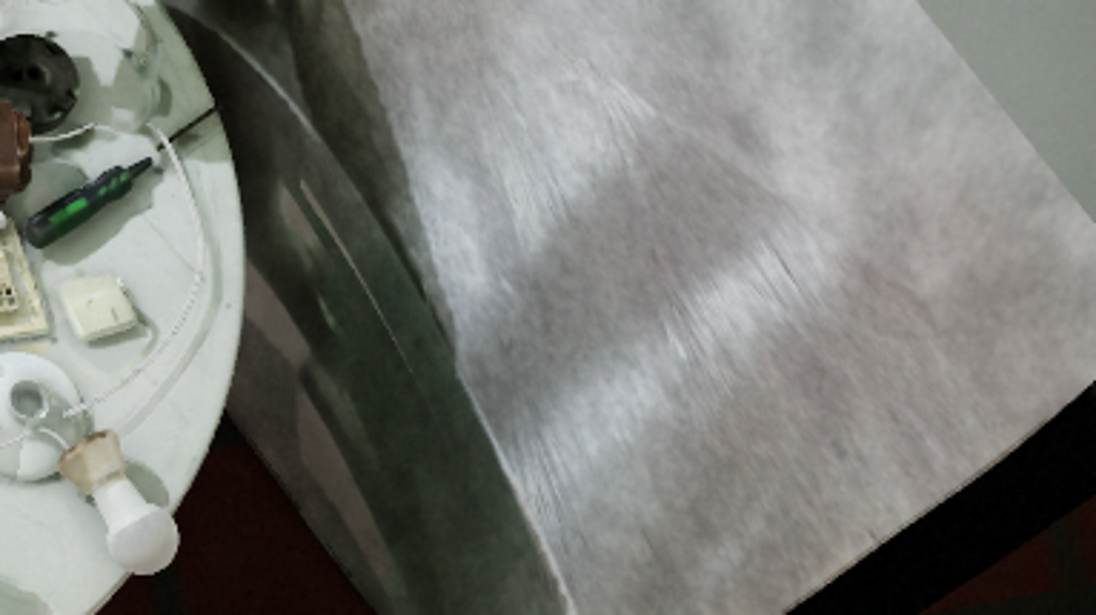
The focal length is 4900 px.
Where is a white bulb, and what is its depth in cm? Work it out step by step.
Pixel: (124, 507)
Edge pixels: (81, 440), (161, 568)
Apparent size = sqrt((161 - 81)^2 + (568 - 440)^2) = 151 px
Real size: about 12.7 cm
Depth = focal length * real size / apparent size = 4900 * 12.7 / 151 = 412.1 cm
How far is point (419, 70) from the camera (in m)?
4.372
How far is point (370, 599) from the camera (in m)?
4.936
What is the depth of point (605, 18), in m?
4.115
